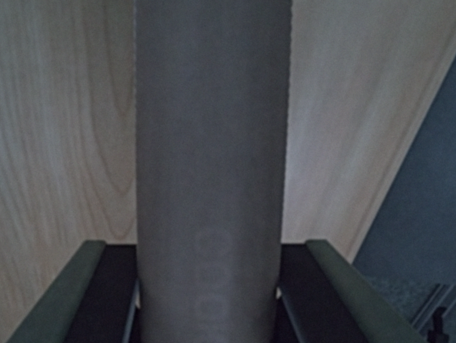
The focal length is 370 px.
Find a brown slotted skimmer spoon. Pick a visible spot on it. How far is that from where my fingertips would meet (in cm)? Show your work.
Where the fingertips would meet: pixel (205, 294), depth: about 7.4 cm
Brown slotted skimmer spoon: pixel (219, 189), depth: about 4.9 cm
Forward = object depth - fingertip depth = 4.9 - 7.4 = -2.5 cm
Right of the fingertips: about 0.1 cm
Down from the fingertips: about -2.0 cm
Distance = sqrt(forward^2 + right^2 + down^2) = sqrt((-2.5)^2 + 0.1^2 + (-2.0)^2) = 3.2 cm
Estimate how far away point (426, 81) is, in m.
0.143
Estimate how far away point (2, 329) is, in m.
0.238
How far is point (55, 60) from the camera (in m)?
0.142
